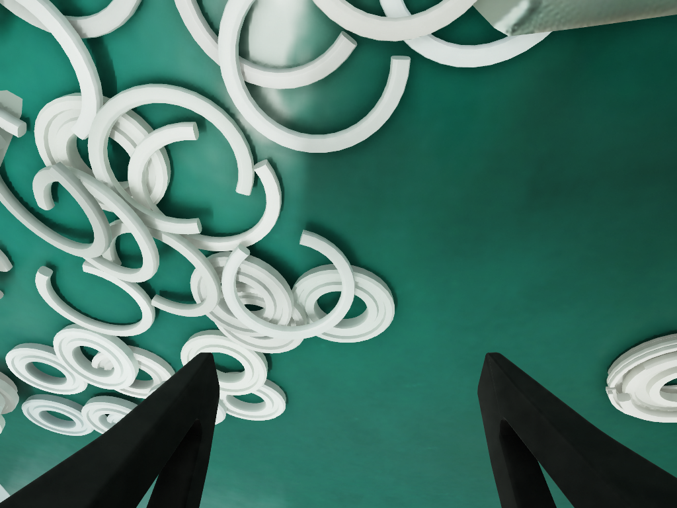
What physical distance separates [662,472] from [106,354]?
0.687ft

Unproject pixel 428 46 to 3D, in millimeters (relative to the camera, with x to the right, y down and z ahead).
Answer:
(22, -50, 105)

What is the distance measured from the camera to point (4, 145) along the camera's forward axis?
0.13 metres

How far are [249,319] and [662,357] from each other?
0.16 meters

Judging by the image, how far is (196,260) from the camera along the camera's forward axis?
0.15 meters

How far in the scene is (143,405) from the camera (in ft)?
0.26

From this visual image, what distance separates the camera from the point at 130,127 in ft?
0.42

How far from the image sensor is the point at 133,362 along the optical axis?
0.20 meters

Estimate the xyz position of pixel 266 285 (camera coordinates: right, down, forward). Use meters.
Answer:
(-0.026, 0.012, 0.159)

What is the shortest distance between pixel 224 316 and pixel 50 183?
0.07 meters

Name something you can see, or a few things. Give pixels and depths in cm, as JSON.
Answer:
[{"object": "white open ring", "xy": [238, 305], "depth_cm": 16.0}, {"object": "small white washer", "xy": [75, 361], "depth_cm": 21.1}]

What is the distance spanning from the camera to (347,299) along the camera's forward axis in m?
0.16

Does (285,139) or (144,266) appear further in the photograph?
(144,266)

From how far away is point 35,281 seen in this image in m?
0.18

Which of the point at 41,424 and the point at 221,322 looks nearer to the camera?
the point at 221,322

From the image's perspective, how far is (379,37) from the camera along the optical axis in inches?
4.01

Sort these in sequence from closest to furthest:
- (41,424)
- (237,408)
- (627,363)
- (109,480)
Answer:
1. (109,480)
2. (627,363)
3. (237,408)
4. (41,424)
